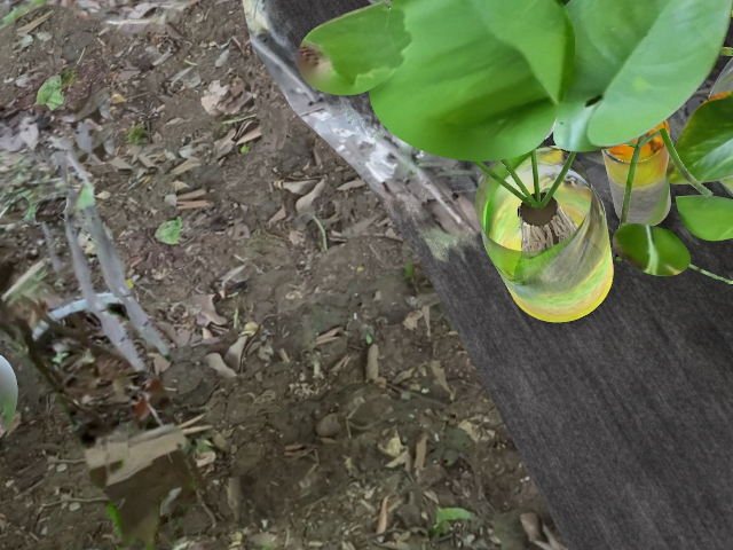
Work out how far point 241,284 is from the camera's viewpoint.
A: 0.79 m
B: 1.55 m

B

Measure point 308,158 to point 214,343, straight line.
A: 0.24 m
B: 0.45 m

B

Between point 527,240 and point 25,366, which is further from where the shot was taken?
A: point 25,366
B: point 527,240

A

